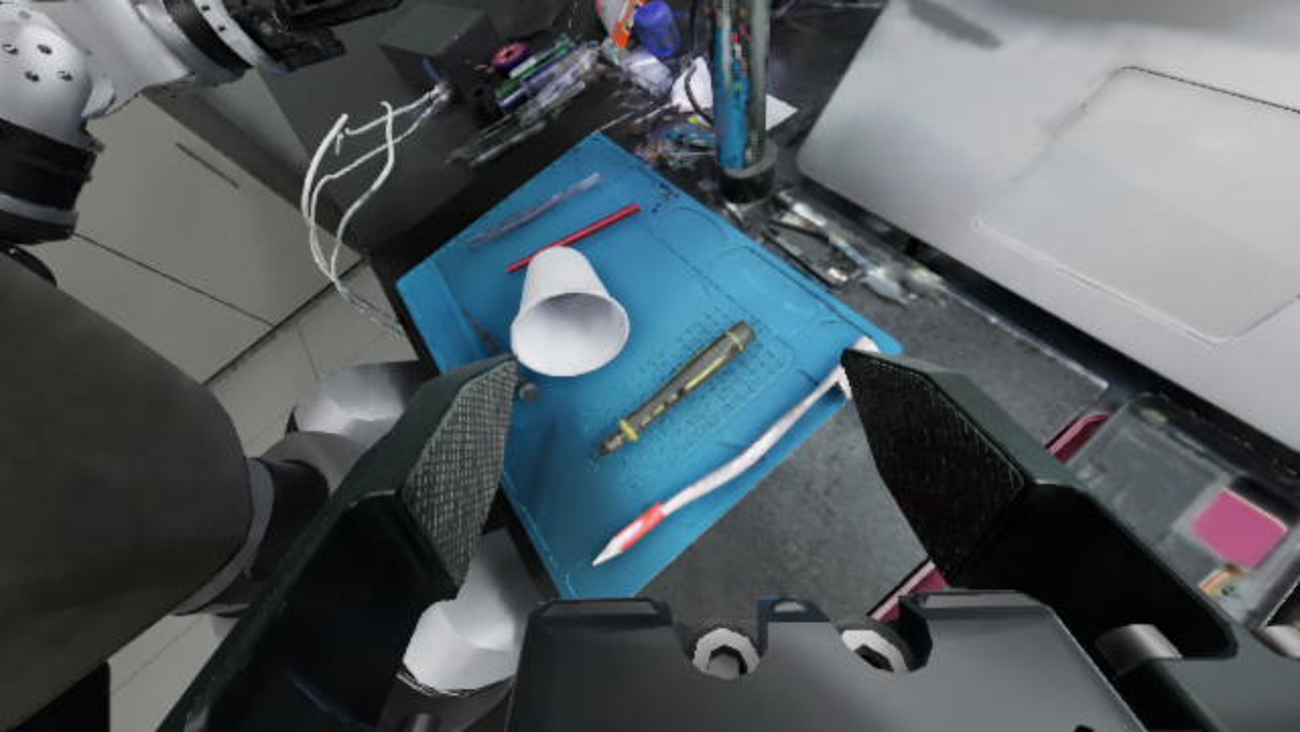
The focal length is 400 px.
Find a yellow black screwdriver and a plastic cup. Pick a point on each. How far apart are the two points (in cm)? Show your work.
Yellow black screwdriver: pixel (703, 364), depth ≈ 23.5 cm
Plastic cup: pixel (569, 324), depth ≈ 28.7 cm
Offset across the image ≈ 9.3 cm
Depth offset = 28.7 - 23.5 = 5.2 cm
Distance = √(offset across the image² + depth offset²) = √(9.3² + 5.2²) = 10.7 cm
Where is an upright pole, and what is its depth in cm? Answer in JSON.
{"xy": [754, 181], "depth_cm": 28.2}
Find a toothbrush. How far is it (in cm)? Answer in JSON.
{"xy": [744, 456], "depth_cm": 21.2}
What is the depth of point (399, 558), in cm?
6.1
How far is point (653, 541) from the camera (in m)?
0.22
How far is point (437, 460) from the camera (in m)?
0.06
